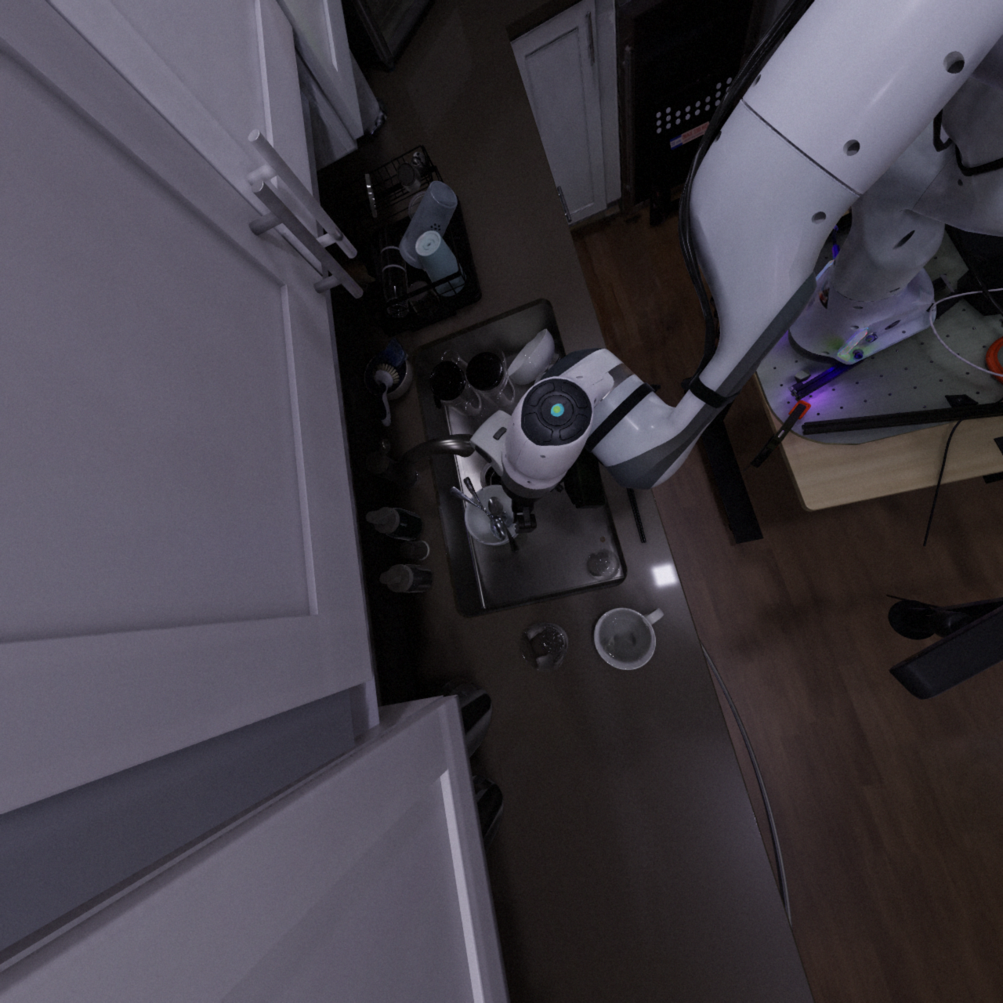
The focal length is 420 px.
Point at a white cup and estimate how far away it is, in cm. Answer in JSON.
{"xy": [617, 642], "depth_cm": 81.0}
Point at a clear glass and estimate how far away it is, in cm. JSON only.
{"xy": [548, 651], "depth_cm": 86.6}
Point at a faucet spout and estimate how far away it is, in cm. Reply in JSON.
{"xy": [400, 474], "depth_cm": 95.3}
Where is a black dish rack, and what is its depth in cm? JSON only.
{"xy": [406, 295], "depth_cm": 102.0}
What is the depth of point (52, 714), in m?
0.158
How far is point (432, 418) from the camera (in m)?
1.183
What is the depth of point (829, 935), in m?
1.342
